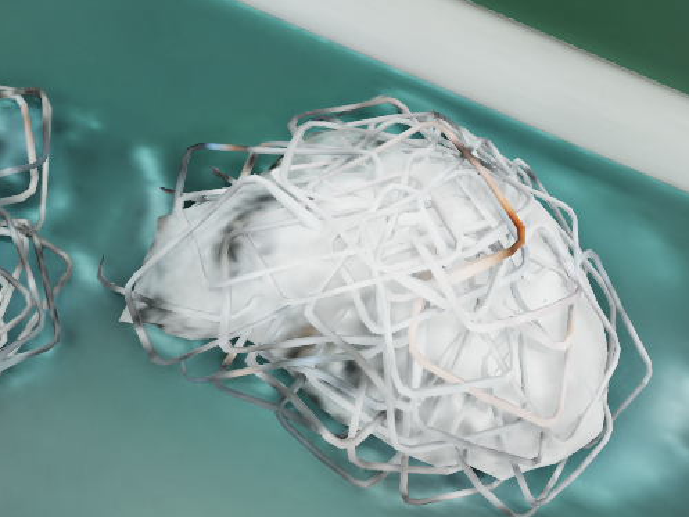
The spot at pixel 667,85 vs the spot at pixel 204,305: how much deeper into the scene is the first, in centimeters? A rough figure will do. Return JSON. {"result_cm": 11}
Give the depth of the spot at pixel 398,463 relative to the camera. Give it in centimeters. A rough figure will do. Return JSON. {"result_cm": 27}
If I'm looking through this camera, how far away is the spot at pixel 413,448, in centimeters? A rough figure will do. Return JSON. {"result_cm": 25}
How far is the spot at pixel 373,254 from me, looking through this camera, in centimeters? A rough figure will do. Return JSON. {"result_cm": 26}
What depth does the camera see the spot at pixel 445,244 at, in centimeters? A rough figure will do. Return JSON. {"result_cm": 27}
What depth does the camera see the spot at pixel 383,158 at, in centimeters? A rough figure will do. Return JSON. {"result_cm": 29}
